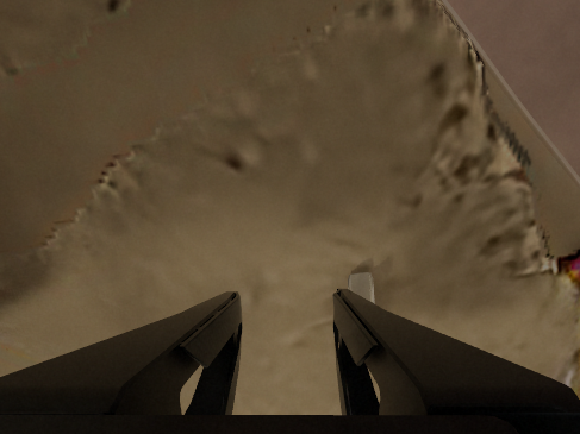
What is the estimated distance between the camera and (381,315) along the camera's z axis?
0.276 feet

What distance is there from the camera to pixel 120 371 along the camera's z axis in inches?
2.14

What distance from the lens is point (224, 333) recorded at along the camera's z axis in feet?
0.300

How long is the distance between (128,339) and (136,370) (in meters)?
0.017

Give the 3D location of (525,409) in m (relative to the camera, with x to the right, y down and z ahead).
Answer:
(0.029, 0.024, 0.044)

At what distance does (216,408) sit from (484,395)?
0.242 ft

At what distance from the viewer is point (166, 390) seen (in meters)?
0.062

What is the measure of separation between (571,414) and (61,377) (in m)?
0.068

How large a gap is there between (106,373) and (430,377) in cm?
4.6

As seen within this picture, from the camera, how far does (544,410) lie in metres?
0.044

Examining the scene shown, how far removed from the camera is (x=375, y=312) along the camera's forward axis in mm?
88

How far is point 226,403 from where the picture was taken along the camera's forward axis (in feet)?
0.325

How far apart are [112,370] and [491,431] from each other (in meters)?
0.051

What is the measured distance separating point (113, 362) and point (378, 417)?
0.041 m

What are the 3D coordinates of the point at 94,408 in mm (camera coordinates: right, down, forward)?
(-25, 24, 47)

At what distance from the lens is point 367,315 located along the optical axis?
0.084 metres

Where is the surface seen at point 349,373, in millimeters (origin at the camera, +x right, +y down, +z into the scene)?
(17, 46, 104)

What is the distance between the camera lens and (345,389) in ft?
0.332
